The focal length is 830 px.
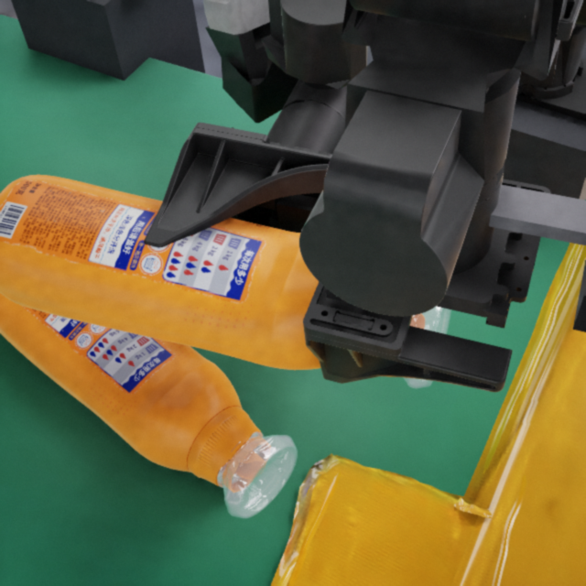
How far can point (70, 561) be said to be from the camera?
58.2cm

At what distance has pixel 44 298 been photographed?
0.51 meters

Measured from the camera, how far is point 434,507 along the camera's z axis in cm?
59.0

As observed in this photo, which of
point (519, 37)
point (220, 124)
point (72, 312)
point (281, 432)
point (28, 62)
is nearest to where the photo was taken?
point (519, 37)

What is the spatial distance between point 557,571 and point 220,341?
0.28m

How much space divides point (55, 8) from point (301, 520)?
0.61 metres

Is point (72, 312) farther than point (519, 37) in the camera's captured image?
Yes

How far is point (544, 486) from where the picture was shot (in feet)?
1.94

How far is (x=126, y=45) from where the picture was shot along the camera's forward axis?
90.1 centimetres

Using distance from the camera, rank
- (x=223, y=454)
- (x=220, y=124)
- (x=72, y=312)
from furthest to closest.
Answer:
(x=220, y=124) > (x=223, y=454) > (x=72, y=312)

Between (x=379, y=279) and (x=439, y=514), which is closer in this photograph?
(x=379, y=279)

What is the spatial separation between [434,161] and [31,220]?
31.7cm

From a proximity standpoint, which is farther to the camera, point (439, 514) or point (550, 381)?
point (550, 381)

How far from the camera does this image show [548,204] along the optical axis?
1.249 ft

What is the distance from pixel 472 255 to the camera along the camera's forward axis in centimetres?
39.3

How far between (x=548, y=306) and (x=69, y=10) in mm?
577

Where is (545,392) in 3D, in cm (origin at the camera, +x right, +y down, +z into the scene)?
(19.3, 7.6, 63.8)

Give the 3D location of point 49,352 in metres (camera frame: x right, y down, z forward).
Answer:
(-0.182, 0.045, 0.624)

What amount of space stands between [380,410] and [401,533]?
9.9 centimetres

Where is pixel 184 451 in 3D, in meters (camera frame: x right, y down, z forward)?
(-0.075, 0.109, 0.574)

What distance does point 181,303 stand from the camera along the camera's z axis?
48.2 cm

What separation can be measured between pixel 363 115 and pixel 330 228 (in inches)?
1.61

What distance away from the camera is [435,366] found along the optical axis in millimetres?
397
